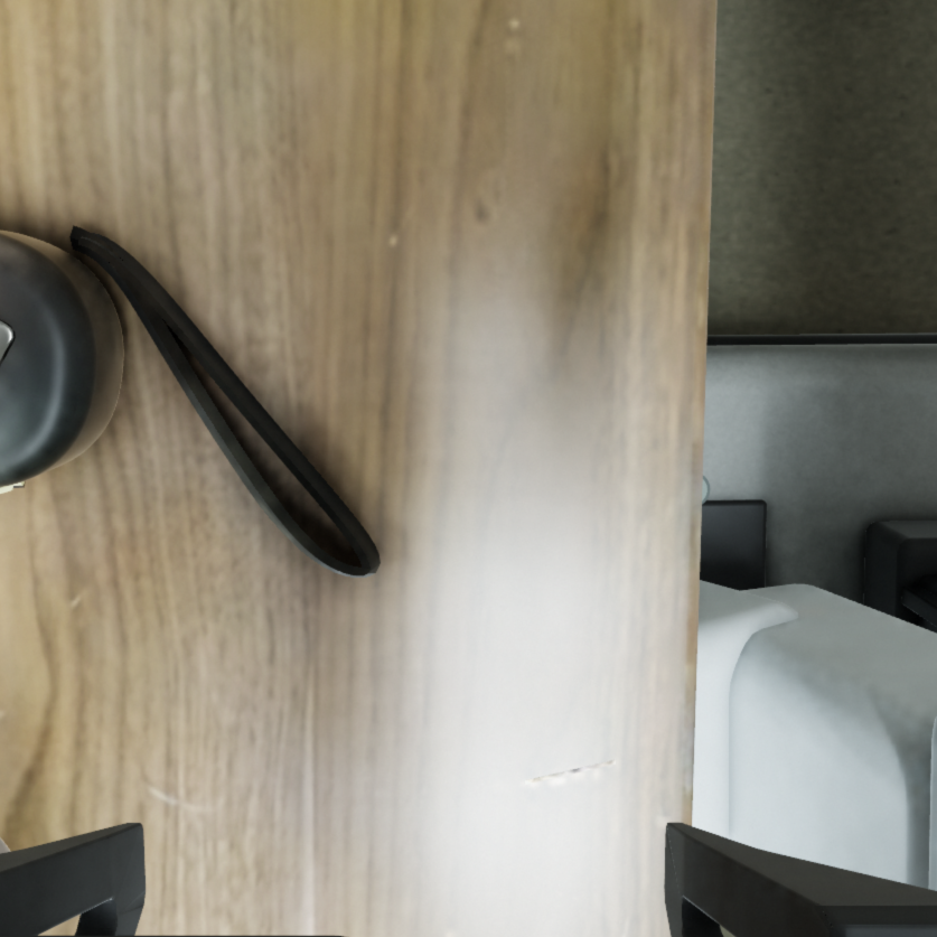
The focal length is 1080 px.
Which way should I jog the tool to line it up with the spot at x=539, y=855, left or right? right
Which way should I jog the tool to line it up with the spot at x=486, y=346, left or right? right
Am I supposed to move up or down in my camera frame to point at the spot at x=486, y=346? up
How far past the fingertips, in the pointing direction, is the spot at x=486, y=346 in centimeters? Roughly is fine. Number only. 12
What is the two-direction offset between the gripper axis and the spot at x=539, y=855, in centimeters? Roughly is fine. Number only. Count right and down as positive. [3, 6]
